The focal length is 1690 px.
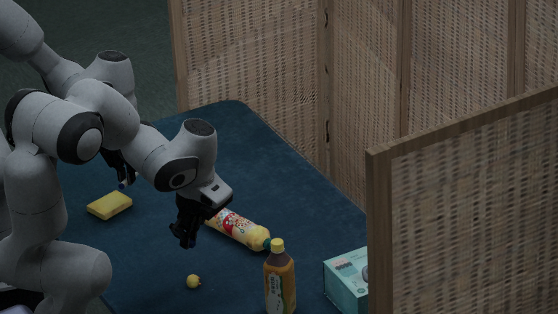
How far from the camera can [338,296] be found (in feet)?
12.634

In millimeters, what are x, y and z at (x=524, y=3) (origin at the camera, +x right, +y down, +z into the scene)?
(546, -340, 3759)

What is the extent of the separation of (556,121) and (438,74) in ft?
4.585

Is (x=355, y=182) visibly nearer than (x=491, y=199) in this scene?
No

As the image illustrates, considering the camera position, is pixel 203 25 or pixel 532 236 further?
pixel 203 25

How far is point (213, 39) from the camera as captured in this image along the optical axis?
458.2 centimetres

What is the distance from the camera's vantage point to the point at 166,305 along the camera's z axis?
3.908 metres

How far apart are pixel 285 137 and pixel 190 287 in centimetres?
101.1

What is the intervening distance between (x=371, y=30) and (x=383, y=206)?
72.95 inches

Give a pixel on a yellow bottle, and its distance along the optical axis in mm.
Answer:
(247, 235), 4043 mm

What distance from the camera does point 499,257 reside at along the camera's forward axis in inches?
112.89

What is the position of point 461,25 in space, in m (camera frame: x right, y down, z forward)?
(0.433, -0.313, 4.013)

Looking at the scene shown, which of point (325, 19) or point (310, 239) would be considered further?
point (325, 19)

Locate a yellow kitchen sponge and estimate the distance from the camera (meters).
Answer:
[120,204], 4.221 meters

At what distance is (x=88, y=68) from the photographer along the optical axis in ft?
12.890

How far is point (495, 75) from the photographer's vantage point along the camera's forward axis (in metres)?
3.959

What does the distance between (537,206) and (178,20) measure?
72.06 inches

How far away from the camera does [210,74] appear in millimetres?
4633

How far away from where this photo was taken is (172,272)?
401.5cm
